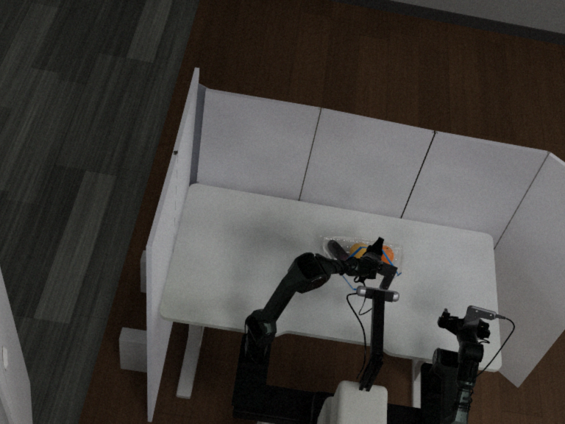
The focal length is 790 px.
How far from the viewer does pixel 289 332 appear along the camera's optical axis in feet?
8.91

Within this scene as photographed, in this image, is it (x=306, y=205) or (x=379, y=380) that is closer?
(x=306, y=205)

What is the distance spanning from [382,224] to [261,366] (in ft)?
2.67

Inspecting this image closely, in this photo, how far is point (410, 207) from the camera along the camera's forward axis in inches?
119.02

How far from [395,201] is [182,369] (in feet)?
3.78

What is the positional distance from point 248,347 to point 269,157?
2.475 ft

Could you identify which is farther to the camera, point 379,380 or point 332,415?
point 379,380

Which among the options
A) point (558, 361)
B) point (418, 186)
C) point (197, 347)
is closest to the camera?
point (418, 186)

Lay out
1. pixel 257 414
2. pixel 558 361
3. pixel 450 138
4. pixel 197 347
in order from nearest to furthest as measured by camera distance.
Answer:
pixel 257 414 < pixel 450 138 < pixel 197 347 < pixel 558 361

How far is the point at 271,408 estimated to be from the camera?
248.7cm

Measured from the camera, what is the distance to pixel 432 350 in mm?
2732

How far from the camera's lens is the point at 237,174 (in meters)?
2.99

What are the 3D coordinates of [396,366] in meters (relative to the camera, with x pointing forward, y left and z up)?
(3.513, -0.509, -0.689)

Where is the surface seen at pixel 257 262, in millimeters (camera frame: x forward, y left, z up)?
(2861, 88, -181)

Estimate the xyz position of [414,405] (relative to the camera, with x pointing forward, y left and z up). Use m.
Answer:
(3.374, -0.565, -0.829)

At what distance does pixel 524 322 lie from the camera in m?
3.27

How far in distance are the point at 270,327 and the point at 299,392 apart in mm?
268

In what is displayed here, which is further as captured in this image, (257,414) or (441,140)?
(441,140)

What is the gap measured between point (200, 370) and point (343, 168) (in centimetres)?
111.5

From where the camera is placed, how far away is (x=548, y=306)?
3117 mm

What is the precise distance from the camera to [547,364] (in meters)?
3.62

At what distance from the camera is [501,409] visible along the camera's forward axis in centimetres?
345.0

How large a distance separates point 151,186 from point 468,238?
1.65 m
